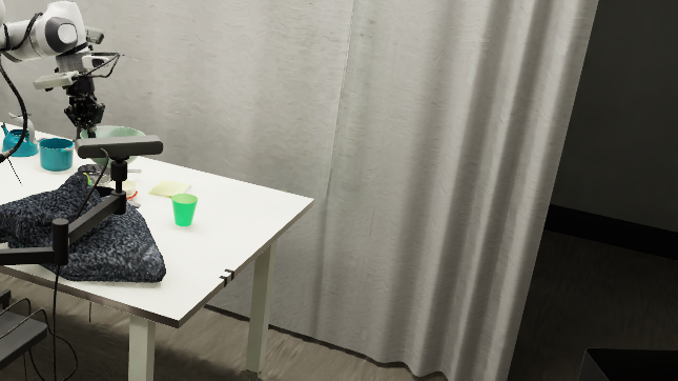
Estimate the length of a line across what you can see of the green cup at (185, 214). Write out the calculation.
Physical span ≈ 10.3 cm
Edge pixels: (185, 193), (185, 227)
Apparent span = 227 - 193 = 34 px
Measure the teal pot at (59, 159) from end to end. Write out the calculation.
Physical span ≈ 11.0 cm
Edge pixels: (38, 154), (73, 154)
Apparent span = 73 - 38 = 35 px
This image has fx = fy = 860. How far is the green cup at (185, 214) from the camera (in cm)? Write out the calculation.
Distance = focal length * physical span / apparent span = 860 * 10.3 / 34 = 260.5 cm
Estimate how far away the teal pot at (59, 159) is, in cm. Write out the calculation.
Distance = focal length * physical span / apparent span = 860 * 11.0 / 35 = 270.3 cm
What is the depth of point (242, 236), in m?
2.482
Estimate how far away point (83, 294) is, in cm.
211.4
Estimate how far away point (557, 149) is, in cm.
276.8
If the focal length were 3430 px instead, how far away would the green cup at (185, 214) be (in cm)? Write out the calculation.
Distance = focal length * physical span / apparent span = 3430 * 10.3 / 34 = 1039.1 cm
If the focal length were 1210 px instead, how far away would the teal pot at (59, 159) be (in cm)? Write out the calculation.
Distance = focal length * physical span / apparent span = 1210 * 11.0 / 35 = 380.3 cm
